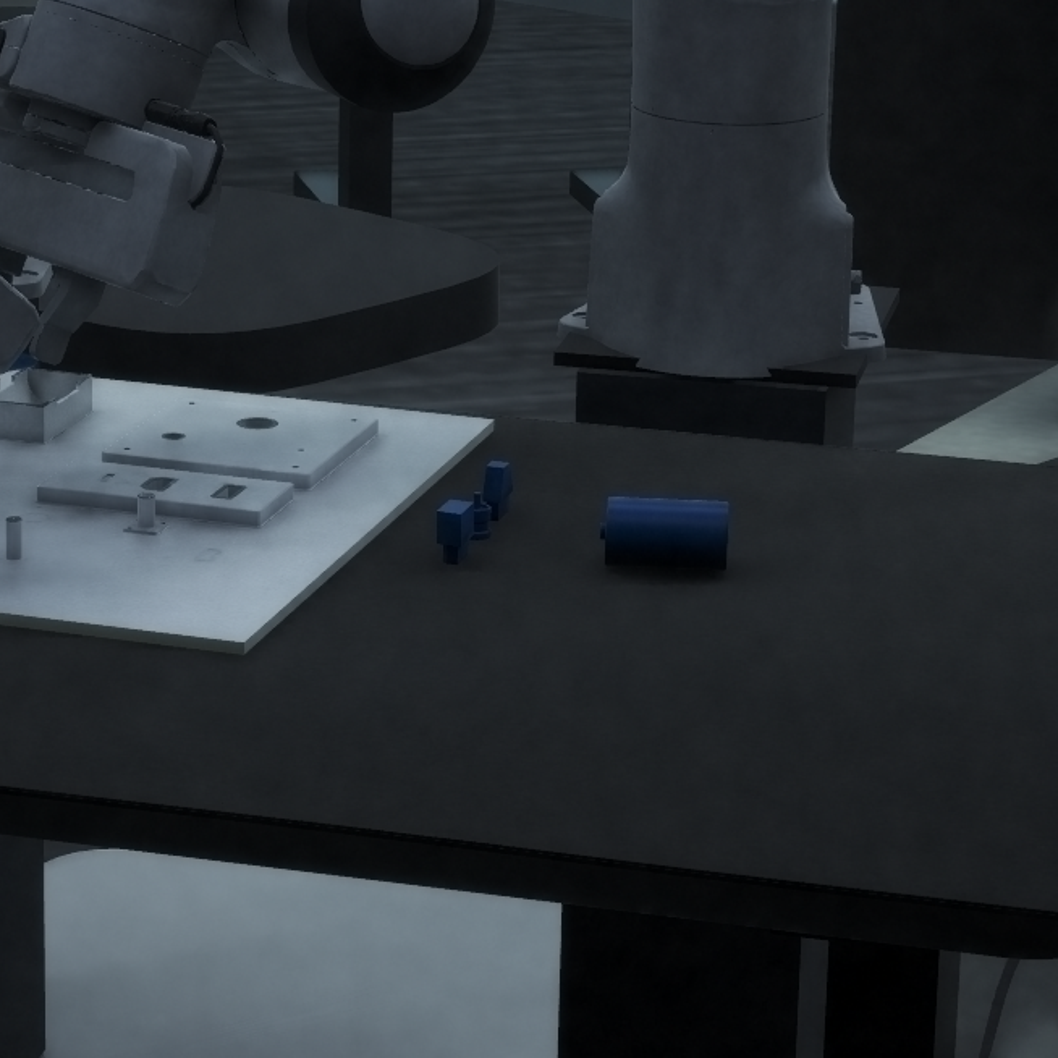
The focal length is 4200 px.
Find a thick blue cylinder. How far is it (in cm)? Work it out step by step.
Pixel: (649, 541)
Edge pixels: (600, 530), (727, 536)
Span in pixels = sqrt((727 - 600)**2 + (536 - 530)**2) = 127 px
Actual span ~ 6.2 cm
Distance = focal length * actual span / span in pixels = 4200 * 6.2 / 127 = 205.0 cm
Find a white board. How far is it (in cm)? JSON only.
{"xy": [170, 562], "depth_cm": 197.4}
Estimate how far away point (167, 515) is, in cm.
204.0
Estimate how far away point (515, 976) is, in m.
2.823
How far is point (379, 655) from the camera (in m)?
1.869
